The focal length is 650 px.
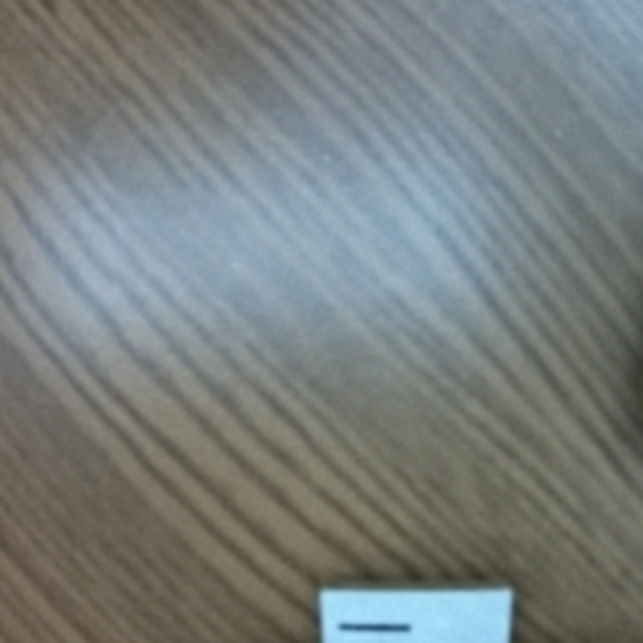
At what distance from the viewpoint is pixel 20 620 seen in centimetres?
13.4

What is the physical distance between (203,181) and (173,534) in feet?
0.23

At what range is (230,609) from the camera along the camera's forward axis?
0.414 ft

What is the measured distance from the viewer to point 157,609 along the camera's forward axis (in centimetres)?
12.8

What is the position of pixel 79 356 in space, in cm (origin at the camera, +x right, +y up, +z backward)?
(-5.0, -0.7, -12.8)

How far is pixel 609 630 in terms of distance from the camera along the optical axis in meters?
0.12

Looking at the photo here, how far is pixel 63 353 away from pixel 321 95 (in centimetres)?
7.3

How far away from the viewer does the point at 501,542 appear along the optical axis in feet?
0.39

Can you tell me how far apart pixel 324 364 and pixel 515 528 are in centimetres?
4.9

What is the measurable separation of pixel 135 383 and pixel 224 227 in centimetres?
3.6

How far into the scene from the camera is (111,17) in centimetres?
12.4

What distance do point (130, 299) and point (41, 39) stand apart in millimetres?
63

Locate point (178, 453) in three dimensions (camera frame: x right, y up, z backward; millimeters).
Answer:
(-29, -26, -126)

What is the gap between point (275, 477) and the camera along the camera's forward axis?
123 millimetres

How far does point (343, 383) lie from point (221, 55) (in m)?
0.07

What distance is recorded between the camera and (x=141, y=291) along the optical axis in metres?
0.12

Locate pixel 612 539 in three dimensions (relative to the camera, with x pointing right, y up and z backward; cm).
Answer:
(5.8, -4.4, -11.6)

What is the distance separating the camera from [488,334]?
0.384 ft
